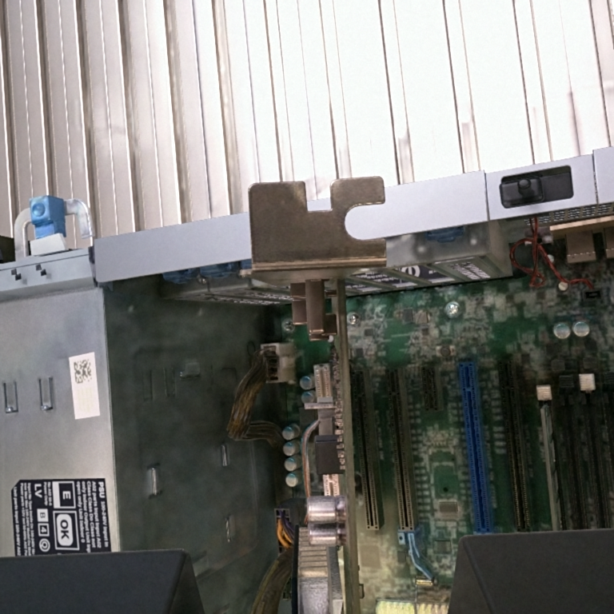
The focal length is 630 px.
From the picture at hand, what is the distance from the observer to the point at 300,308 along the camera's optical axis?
0.511 feet

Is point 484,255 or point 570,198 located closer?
point 570,198

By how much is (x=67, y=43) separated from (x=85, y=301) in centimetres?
32.5

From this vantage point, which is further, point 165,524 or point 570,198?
point 165,524

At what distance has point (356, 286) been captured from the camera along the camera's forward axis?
15.01 inches

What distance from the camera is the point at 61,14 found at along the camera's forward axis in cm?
50.4

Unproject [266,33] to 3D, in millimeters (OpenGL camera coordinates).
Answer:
(-28, 188, -435)

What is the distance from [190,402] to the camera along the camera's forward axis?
1.040ft

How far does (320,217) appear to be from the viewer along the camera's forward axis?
0.090 m

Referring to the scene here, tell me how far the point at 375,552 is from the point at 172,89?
13.64 inches

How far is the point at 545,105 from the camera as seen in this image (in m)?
0.364

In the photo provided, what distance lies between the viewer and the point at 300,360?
1.286 ft

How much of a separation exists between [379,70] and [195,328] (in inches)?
8.10

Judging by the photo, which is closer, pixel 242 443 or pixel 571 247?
pixel 571 247

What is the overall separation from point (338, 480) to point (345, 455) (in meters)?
0.245

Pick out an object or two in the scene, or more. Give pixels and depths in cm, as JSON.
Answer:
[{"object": "ram stick", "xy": [554, 503], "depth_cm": 30.5}, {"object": "graphics card", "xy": [304, 246], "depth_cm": 9.0}]

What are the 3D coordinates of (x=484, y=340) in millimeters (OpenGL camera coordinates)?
(98, -19, -348)

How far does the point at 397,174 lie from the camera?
1.299ft
